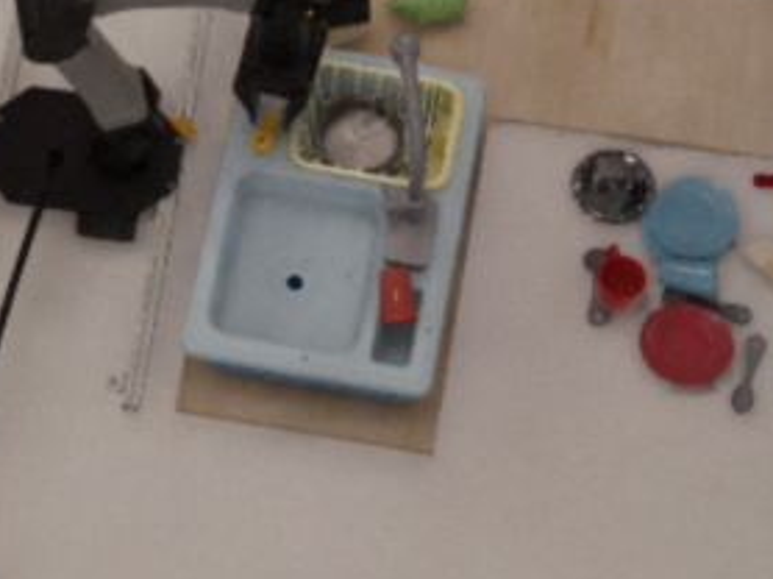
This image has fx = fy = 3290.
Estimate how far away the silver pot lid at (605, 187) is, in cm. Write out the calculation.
Actual span ≈ 9.8 cm
Opposite edges: (570, 187), (656, 187)
Span in pixels = 656 - 570 = 86 px
Distance from the camera = focal length * actual span / span in pixels = 3290 * 9.8 / 86 = 374.9 cm
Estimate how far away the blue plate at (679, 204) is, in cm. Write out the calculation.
Actual span ≈ 9.8 cm
Opposite edges: (656, 235), (732, 197)
Span in pixels = sqrt((732 - 656)^2 + (235 - 197)^2) = 85 px
Distance from the camera = focal length * actual span / span in pixels = 3290 * 9.8 / 85 = 379.3 cm
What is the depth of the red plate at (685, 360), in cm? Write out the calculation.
Actual span ≈ 9.7 cm
Opposite edges: (645, 345), (734, 345)
Span in pixels = 734 - 645 = 89 px
Distance from the camera = focal length * actual span / span in pixels = 3290 * 9.7 / 89 = 358.6 cm
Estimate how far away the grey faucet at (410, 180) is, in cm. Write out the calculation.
Actual span ≈ 26.9 cm
Opposite edges: (410, 33), (410, 270)
Span in pixels = 270 - 33 = 237 px
Distance from the camera = focal length * actual span / span in pixels = 3290 * 26.9 / 237 = 373.4 cm
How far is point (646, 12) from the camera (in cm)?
386.5
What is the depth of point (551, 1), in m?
3.877
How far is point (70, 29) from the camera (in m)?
3.425
